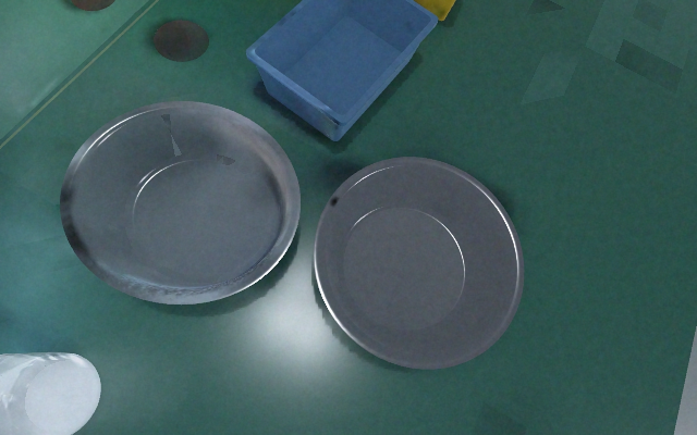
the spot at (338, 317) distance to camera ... 254 mm
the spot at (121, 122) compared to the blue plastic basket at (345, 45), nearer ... The spot at (121, 122)
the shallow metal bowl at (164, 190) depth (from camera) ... 317 mm
